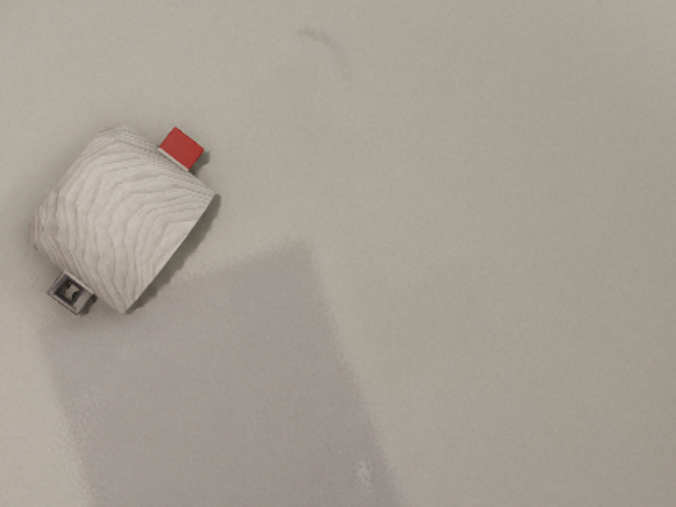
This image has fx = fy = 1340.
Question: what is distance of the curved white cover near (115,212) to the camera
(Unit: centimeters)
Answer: 66.9 centimeters

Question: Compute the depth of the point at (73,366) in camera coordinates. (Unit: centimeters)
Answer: 70.1 centimeters

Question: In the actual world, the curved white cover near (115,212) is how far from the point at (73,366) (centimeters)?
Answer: 9.1 centimeters

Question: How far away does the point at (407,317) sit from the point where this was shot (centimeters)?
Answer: 75.6 centimeters

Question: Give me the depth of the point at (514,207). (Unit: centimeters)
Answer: 78.1 centimeters

